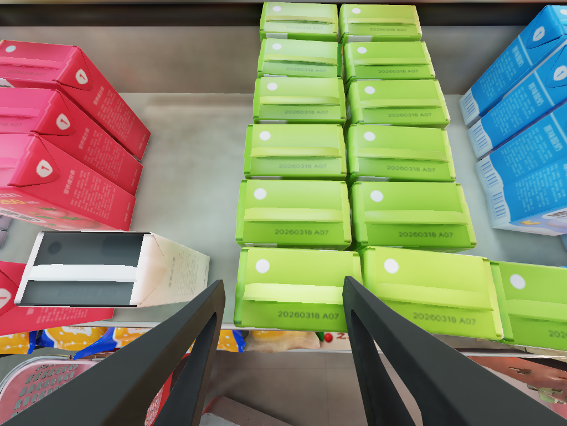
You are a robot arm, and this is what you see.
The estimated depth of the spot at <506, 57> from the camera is 22.7 cm.
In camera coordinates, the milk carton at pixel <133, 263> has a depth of 12.1 cm.
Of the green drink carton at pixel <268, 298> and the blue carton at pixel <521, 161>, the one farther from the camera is the blue carton.
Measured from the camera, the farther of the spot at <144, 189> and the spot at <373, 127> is the spot at <144, 189>.
